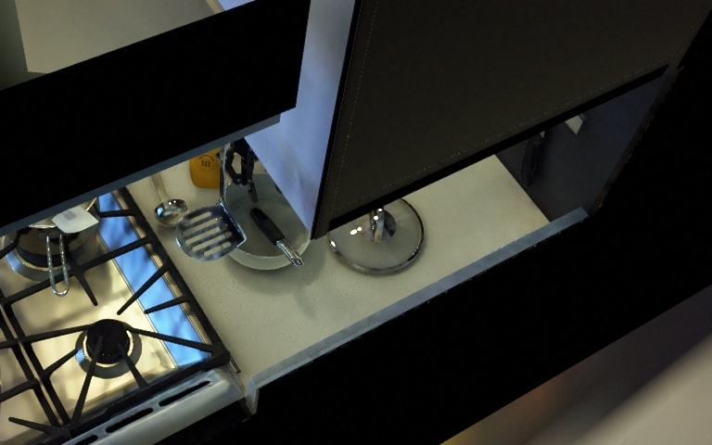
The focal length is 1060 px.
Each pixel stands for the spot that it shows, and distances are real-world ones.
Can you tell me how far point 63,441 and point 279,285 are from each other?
0.448 metres

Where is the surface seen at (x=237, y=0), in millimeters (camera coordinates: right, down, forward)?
(-135, -253, 1205)

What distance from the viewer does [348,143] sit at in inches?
45.38

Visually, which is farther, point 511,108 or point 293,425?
point 293,425

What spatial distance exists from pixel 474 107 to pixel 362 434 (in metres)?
1.082

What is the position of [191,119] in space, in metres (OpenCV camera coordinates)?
(-0.148, -0.093, 0.953)

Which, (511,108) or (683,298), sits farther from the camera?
(683,298)

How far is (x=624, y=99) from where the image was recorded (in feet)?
5.477

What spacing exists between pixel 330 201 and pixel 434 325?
675mm

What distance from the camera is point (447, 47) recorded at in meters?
1.110

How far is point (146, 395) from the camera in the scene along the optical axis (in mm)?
1646

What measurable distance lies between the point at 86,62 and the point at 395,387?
1322 millimetres

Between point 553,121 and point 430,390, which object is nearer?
point 553,121

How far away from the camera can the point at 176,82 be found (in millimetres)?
899

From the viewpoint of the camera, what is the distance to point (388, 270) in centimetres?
186.4

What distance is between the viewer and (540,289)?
2.070 meters

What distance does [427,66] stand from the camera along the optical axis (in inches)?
44.02
